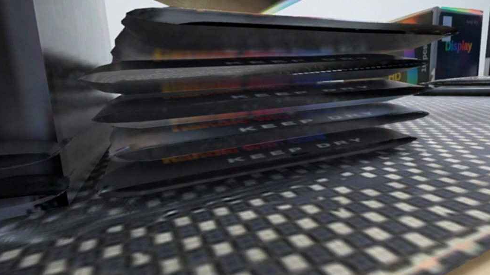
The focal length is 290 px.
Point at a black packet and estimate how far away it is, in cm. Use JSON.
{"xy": [223, 75], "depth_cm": 22.3}
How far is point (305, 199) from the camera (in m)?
0.065
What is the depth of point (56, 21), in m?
0.072
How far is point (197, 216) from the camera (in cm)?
6.1
